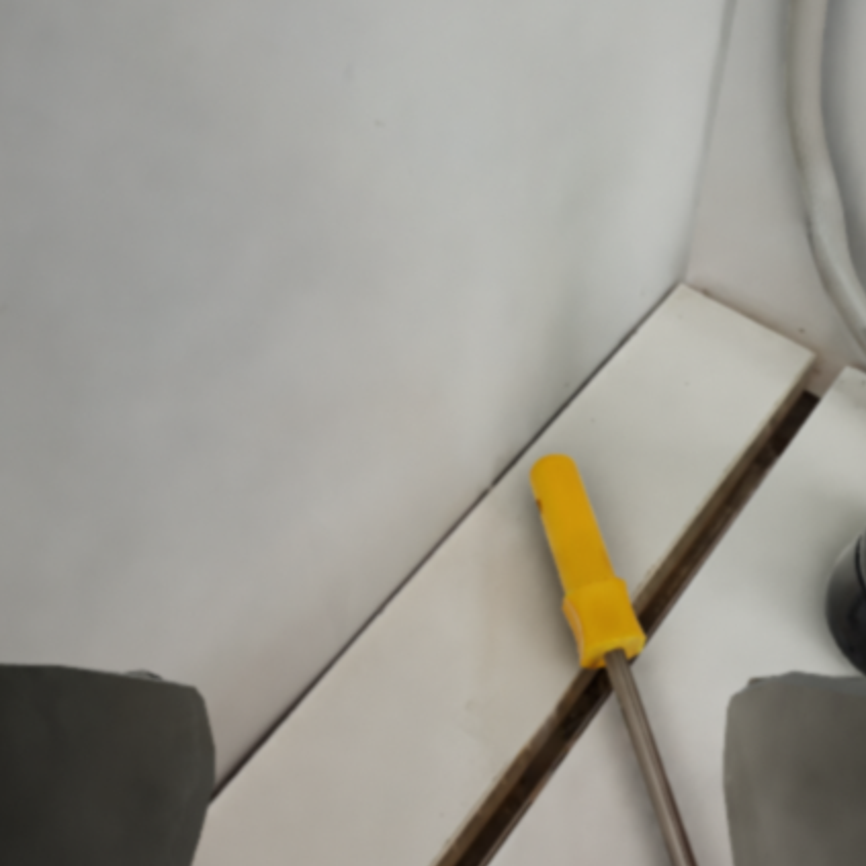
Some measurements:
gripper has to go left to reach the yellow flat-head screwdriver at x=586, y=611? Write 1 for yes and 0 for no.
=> 0
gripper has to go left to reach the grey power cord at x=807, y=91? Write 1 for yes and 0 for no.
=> 0
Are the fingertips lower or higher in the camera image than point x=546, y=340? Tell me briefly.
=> The fingertips are lower in the camera image.
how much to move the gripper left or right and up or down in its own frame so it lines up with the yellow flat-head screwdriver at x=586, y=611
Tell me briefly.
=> Move 1.7 centimetres to the right and 10.0 centimetres down.
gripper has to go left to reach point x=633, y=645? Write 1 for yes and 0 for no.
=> 0
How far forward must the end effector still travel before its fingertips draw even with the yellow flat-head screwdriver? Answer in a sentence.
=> The yellow flat-head screwdriver lies ahead of the gripper tips, along the gripper axis, by 13.2 centimetres.
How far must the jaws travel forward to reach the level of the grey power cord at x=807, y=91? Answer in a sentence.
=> The gripper's remaining advance to be level with the grey power cord at x=807, y=91 is 19.9 centimetres.
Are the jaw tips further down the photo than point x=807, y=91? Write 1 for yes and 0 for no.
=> 1.
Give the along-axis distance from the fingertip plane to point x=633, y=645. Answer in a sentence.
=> Looking down the gripper's axis, the fingertips are behind point x=633, y=645 by 12.9 centimetres.
